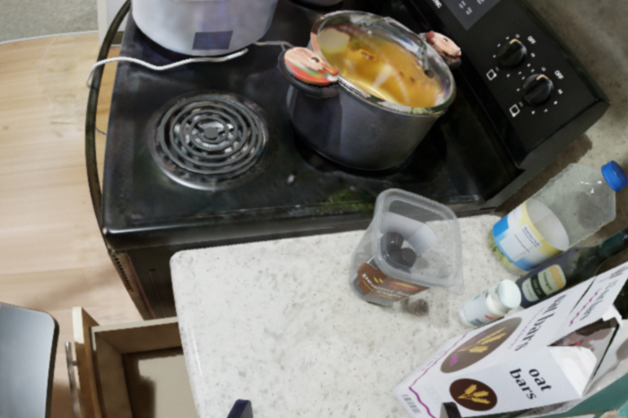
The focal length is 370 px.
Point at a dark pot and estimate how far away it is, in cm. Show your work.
Position in the image: (344, 139)
Endpoints: (289, 85), (416, 146)
Size in pixels = √((416 − 289)² + (146 − 85)²) = 141 px
Actual size ≈ 20.1 cm
Distance from the camera = focal length × actual size / size in pixels = 370 × 20.1 / 141 = 52.7 cm
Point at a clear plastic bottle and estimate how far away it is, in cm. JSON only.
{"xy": [561, 200], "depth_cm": 50.5}
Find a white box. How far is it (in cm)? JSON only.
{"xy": [517, 363], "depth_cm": 27.2}
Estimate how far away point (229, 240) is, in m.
0.464
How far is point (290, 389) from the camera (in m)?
0.408
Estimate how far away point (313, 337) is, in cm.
45.3
